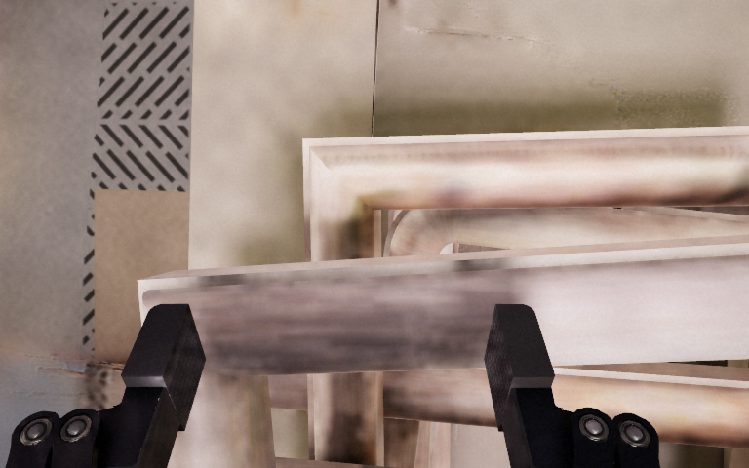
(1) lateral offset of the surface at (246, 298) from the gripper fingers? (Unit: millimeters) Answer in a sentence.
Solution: That's 34 mm to the left.
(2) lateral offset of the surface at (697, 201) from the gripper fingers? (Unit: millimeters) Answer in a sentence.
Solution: That's 145 mm to the right.
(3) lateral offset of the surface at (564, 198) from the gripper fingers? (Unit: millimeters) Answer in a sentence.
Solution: That's 90 mm to the right.
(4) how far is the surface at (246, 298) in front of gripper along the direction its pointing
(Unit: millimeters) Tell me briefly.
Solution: Roughly 47 mm ahead of the tips.
